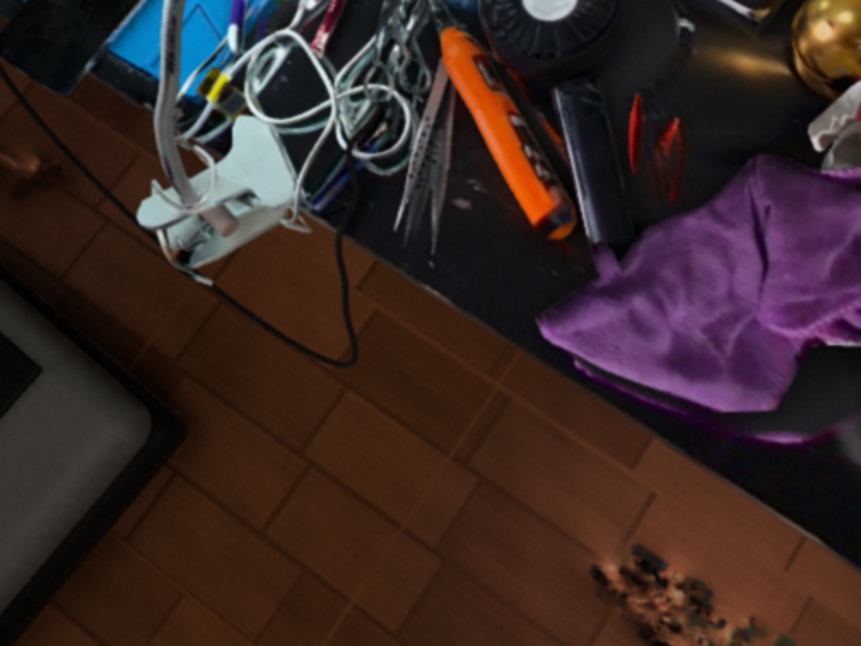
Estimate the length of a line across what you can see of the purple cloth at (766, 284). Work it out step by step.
True size ~ 13.9 cm
Endpoints: (741, 167), (788, 387)
Size in pixels = sqrt((788 - 741)**2 + (387 - 167)**2) = 225 px
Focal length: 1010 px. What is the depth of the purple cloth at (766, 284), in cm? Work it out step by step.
Distance from the camera = focal length * true size / size in pixels = 1010 * 13.9 / 225 = 62.4 cm
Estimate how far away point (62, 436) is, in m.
1.21
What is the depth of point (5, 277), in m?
1.38
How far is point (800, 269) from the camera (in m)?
0.59
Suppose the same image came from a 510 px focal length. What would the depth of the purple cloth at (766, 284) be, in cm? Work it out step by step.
Distance from the camera = focal length * true size / size in pixels = 510 * 13.9 / 225 = 31.5 cm
